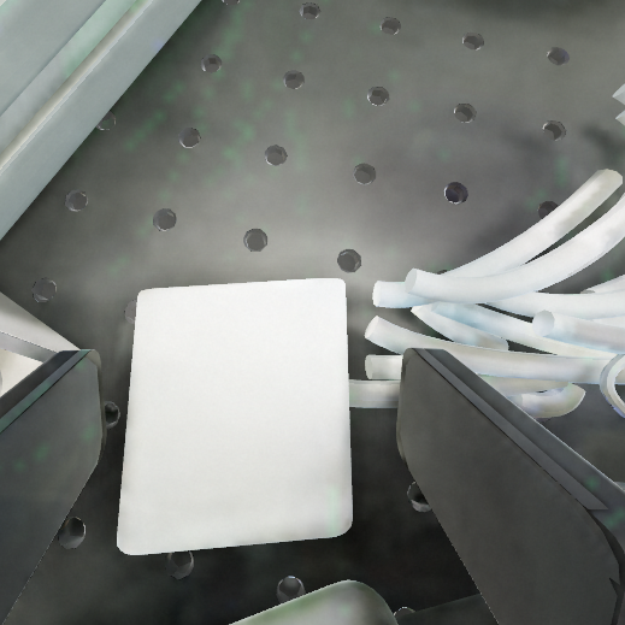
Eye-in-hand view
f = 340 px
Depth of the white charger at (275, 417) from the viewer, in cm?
About 6 cm.
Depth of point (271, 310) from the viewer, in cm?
About 7 cm.
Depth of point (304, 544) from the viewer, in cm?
About 9 cm.
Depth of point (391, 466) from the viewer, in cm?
About 9 cm.
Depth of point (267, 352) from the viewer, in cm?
About 6 cm.
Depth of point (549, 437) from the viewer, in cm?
About 5 cm.
